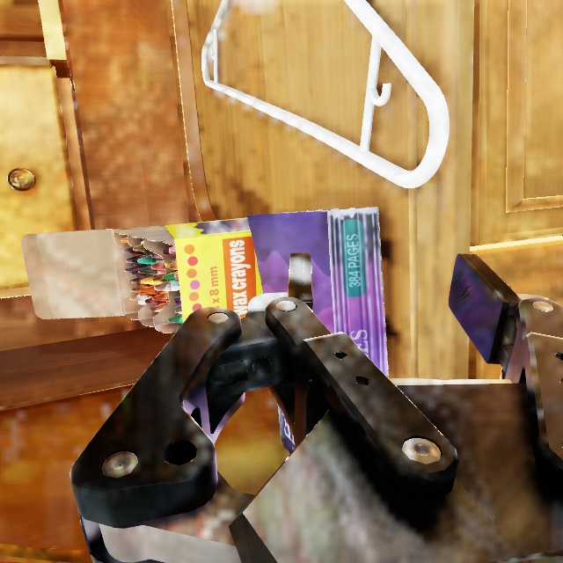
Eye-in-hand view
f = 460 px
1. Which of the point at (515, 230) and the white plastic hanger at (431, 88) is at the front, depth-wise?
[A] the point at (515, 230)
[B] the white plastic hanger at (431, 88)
[B]
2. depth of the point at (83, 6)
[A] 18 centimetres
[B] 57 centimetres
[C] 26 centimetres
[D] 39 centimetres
[B]
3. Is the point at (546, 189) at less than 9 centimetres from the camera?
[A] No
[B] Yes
[A]
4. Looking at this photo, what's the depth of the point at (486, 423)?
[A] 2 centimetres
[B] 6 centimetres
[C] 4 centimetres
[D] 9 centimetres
[D]
